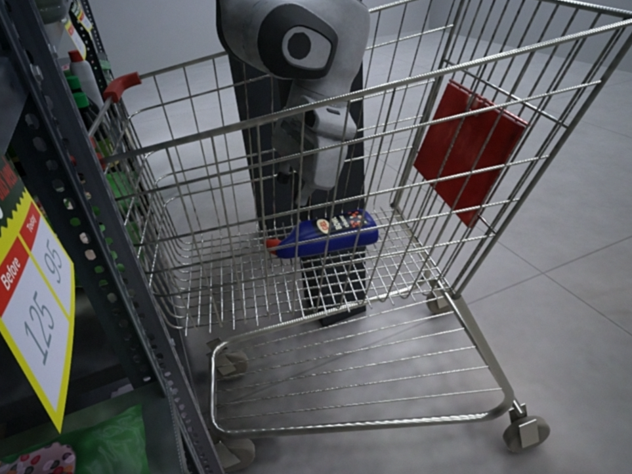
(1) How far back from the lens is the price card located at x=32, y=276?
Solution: 158 millimetres
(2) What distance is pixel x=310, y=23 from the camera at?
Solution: 539 millimetres
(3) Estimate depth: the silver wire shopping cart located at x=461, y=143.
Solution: 713 millimetres
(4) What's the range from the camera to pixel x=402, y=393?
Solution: 1051 millimetres
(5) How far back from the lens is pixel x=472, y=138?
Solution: 684 millimetres
